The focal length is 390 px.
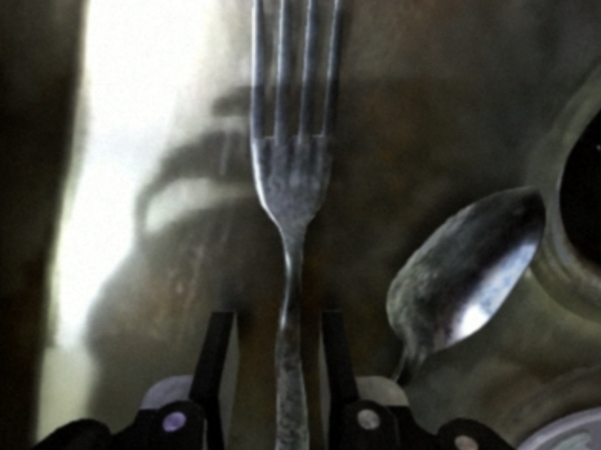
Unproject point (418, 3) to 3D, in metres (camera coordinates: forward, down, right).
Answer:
(0.098, -0.055, 0.029)

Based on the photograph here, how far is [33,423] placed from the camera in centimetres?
14.8

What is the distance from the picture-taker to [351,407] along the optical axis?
0.085 meters

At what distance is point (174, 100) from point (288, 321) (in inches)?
2.79

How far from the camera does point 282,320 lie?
11.7 cm

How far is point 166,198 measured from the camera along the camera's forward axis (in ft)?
0.376

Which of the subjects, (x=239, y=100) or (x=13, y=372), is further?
(x=13, y=372)

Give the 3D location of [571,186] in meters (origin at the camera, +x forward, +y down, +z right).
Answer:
(0.170, -0.016, 0.115)

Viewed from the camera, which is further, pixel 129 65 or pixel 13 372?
pixel 13 372

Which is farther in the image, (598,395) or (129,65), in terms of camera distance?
(598,395)

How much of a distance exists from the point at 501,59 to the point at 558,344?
102 mm

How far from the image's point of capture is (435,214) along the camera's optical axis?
12.1cm

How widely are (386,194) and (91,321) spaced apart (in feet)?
0.351

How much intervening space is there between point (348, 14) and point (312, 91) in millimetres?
20

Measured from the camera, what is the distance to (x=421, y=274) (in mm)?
124

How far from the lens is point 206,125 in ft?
0.351

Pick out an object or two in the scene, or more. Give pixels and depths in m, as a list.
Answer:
- spoon (464,254): 0.123 m
- fork (291,185): 0.111 m

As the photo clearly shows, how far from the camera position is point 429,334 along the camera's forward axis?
131mm
